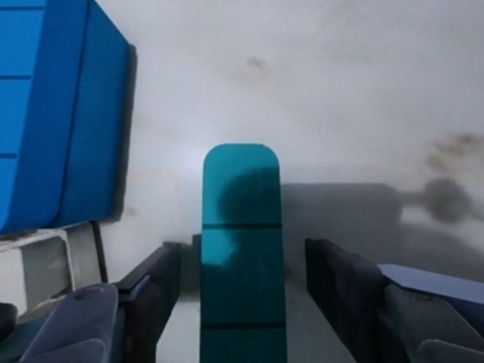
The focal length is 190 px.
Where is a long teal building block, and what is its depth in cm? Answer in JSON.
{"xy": [228, 263], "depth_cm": 6.5}
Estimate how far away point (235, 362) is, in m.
0.061
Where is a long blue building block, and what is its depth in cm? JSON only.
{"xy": [33, 43], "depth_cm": 7.7}
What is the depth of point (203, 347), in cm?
6.1
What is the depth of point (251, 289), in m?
0.064
